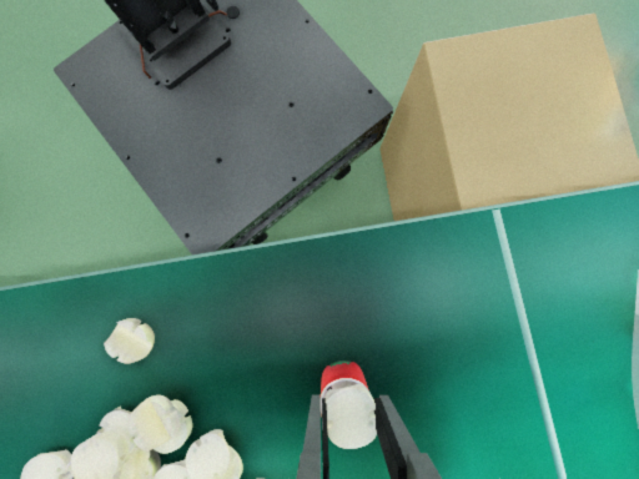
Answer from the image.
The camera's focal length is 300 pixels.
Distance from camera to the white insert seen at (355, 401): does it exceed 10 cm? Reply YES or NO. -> YES
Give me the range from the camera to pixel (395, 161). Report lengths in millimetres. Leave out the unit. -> 840
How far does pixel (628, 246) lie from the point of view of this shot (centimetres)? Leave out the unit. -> 19.7
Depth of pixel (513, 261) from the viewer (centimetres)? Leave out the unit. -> 19.8
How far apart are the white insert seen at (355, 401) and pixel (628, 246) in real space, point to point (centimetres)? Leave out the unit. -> 20.6
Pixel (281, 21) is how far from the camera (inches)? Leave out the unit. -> 25.4
